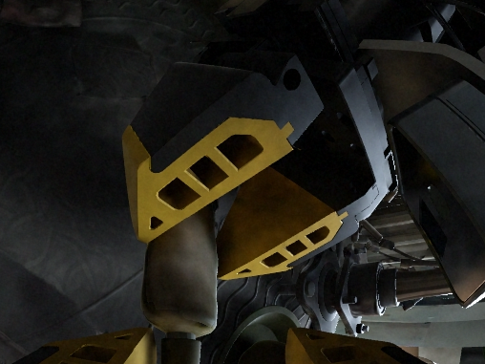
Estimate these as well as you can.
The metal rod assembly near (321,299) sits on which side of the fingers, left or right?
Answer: Right.
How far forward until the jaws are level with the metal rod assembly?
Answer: 0.161m.
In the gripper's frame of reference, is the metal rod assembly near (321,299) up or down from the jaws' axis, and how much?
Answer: 0.105m down.
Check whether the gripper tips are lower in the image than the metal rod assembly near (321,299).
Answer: Yes.
